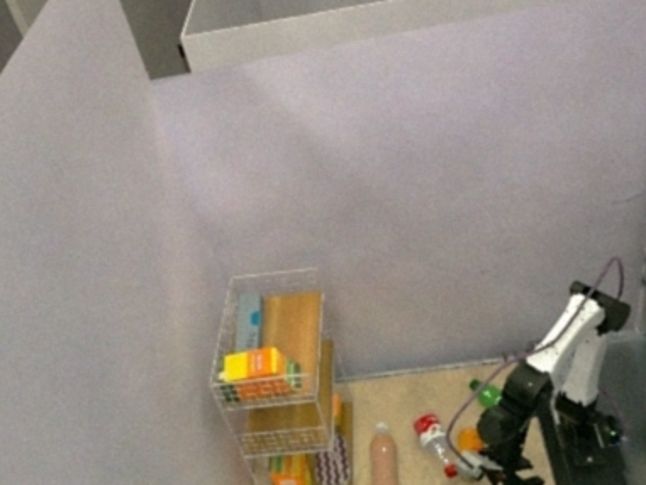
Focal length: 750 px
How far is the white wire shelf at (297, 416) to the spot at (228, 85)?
Looks like 2.4 ft.

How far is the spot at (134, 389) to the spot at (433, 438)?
Looks like 2.7 ft.

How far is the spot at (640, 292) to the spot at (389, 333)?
Looks like 2.1 ft.

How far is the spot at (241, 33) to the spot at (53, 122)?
Looks like 2.6 ft.

